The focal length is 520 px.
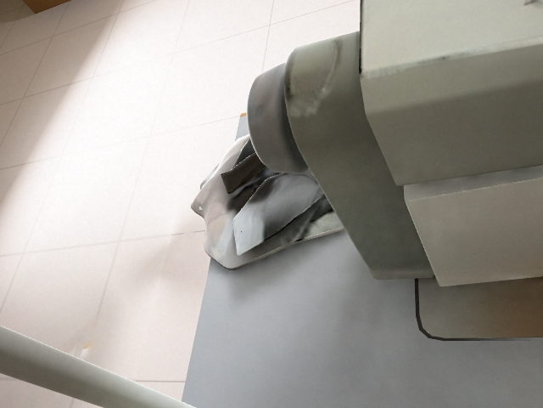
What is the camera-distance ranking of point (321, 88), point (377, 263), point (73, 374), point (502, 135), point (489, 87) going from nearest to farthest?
point (73, 374) < point (489, 87) < point (502, 135) < point (321, 88) < point (377, 263)

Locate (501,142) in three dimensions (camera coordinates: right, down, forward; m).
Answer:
(0.134, -0.036, 0.301)

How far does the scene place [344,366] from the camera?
45.4 centimetres

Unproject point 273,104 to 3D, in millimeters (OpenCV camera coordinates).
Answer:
(1, -66, 344)

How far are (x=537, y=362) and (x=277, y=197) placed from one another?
0.27 m

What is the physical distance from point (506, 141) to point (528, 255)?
0.13 m

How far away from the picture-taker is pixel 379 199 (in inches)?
14.61

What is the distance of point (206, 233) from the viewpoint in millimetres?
585

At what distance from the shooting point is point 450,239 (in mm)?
382

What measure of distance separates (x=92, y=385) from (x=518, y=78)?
243 millimetres

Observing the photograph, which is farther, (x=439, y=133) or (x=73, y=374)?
(x=439, y=133)

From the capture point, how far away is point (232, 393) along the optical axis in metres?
0.48

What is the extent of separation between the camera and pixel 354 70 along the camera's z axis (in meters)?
0.32

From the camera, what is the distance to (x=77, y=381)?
0.646ft

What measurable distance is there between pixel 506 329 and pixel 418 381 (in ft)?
0.27

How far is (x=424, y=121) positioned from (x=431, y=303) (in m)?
0.21

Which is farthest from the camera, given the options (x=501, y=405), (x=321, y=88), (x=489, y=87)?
(x=501, y=405)

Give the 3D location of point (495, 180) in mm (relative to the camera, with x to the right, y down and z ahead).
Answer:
(141, -15, 325)

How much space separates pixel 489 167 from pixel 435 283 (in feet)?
0.54

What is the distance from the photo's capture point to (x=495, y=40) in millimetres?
263

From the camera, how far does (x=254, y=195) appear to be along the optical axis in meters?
0.55

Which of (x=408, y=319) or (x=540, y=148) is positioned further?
(x=408, y=319)
